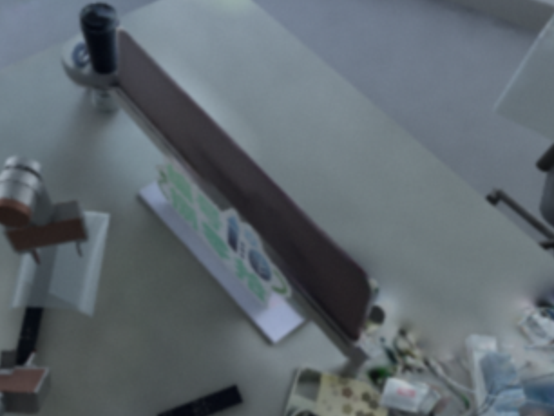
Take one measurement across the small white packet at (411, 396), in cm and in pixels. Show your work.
True size ≈ 11.1 cm
Edge pixels: (383, 392), (437, 400)
Size in pixels = √((437 − 383)² + (400 − 392)²) = 55 px
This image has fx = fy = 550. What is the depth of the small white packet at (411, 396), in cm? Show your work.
Depth = focal length × true size ÷ size in pixels = 550 × 11.1 ÷ 55 = 111.0 cm
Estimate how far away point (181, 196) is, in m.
1.208
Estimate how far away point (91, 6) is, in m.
1.232
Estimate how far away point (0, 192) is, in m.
0.884
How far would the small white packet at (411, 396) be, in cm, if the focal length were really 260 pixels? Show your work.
Depth = focal length × true size ÷ size in pixels = 260 × 11.1 ÷ 55 = 52.5 cm
